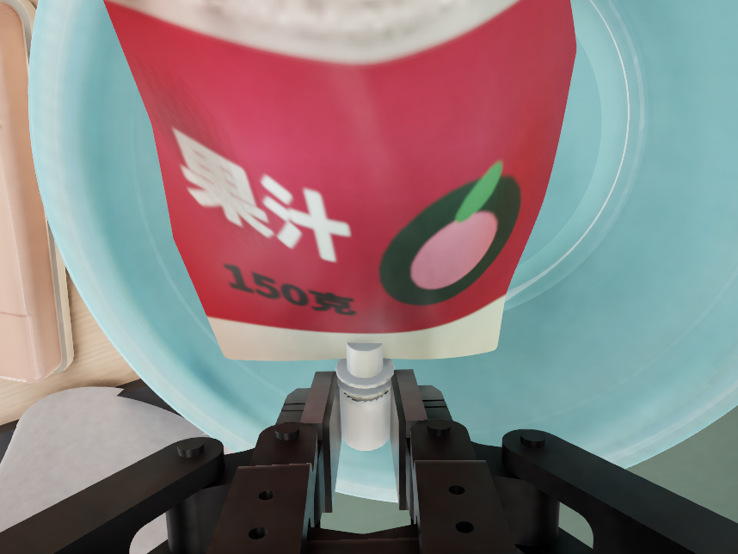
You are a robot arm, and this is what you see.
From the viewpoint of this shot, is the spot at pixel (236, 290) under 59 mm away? No
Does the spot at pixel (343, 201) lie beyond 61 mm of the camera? Yes
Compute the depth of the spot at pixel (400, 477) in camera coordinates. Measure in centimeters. 12 cm, roughly.
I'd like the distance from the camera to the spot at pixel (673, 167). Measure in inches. 8 in from the camera.
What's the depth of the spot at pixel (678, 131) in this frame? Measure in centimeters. It's 20 cm away.
